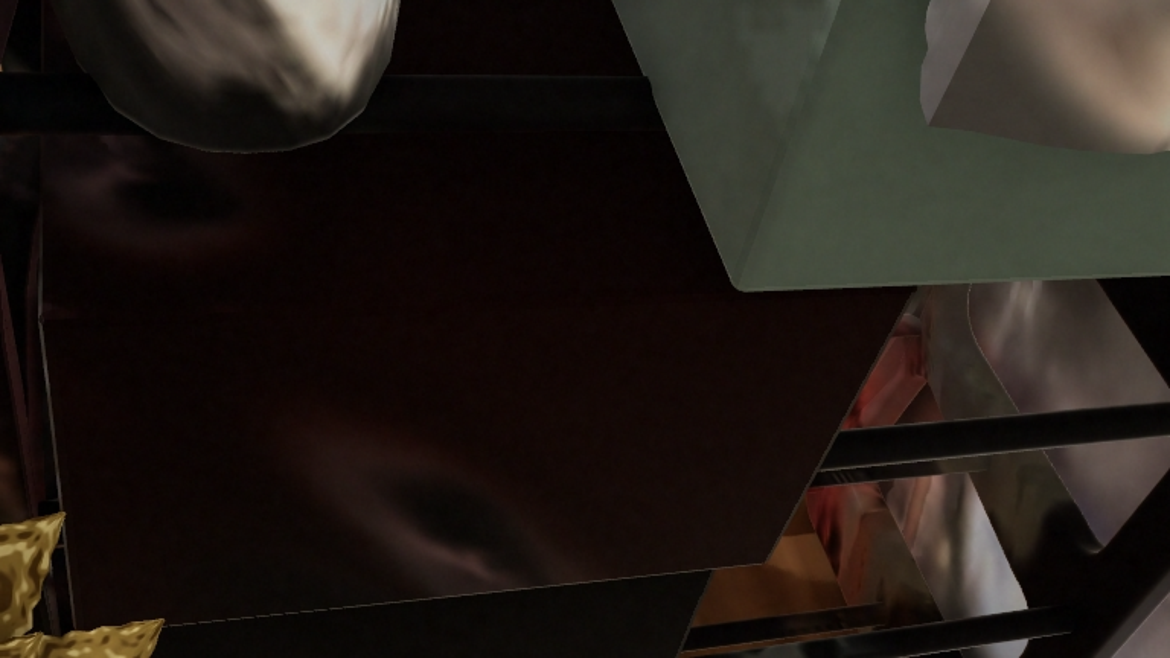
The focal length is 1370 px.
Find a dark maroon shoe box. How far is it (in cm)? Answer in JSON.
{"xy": [191, 491], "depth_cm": 34.2}
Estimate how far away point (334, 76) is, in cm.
29.1
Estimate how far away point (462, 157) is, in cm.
34.9
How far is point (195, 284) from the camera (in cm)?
30.1
